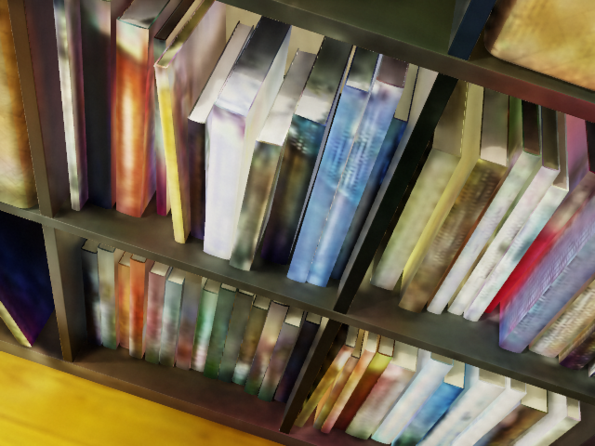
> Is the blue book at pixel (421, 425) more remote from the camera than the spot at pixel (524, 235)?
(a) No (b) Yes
b
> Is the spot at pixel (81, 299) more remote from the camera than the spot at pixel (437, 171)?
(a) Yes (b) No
a
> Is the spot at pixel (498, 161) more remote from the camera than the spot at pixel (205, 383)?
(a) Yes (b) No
b
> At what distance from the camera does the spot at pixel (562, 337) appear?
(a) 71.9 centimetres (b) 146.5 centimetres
a
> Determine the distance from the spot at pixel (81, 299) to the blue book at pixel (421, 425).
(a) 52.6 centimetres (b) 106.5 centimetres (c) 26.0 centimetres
a
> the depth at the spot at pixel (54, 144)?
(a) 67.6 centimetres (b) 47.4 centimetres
a
